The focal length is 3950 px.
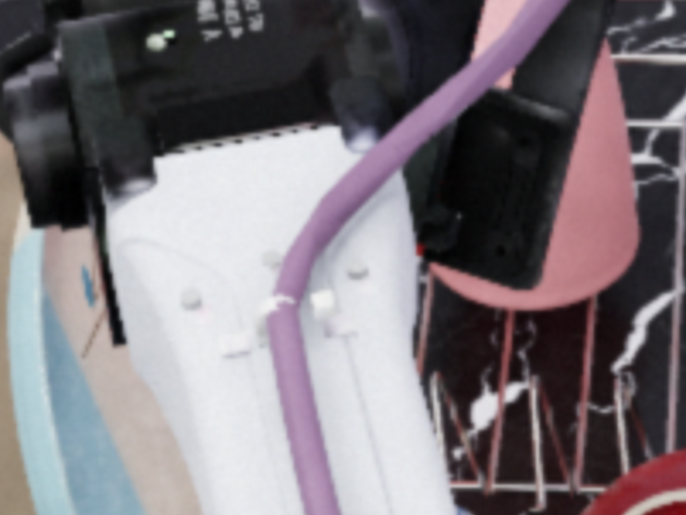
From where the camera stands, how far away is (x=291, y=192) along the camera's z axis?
831 mm

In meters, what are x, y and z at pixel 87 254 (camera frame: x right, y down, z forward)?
(-0.081, -0.001, 1.253)

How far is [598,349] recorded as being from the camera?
145.3 cm

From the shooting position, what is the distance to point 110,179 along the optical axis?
0.835 meters

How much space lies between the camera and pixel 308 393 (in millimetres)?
781

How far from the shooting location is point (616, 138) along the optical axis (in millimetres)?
1406

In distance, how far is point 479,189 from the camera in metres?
1.046

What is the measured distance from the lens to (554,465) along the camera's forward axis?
4.631ft

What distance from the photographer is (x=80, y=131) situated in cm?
84.8

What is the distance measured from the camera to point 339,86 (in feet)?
2.790
